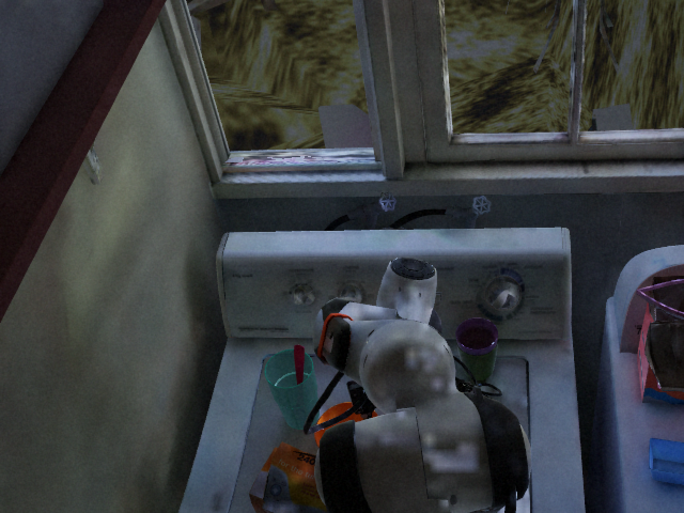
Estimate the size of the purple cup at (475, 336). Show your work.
Physical span ≈ 7.6 cm
Edge pixels: (455, 336), (497, 336)
Apparent span = 497 - 455 = 42 px
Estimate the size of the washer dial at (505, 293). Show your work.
Physical span ≈ 6.1 cm
Edge pixels: (485, 293), (519, 293)
Apparent span = 519 - 485 = 34 px
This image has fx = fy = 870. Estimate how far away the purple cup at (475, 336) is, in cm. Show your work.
Distance from the camera = focal length * physical span / apparent span = 870 * 7.6 / 42 = 157.4 cm
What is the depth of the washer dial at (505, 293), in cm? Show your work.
Distance from the camera = focal length * physical span / apparent span = 870 * 6.1 / 34 = 156.1 cm
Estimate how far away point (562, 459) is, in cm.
147.7
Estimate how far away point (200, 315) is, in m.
1.817
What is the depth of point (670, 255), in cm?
157.4
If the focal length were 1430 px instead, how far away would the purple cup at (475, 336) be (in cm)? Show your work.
Distance from the camera = focal length * physical span / apparent span = 1430 * 7.6 / 42 = 258.8 cm
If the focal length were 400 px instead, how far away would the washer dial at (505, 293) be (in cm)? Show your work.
Distance from the camera = focal length * physical span / apparent span = 400 * 6.1 / 34 = 71.8 cm
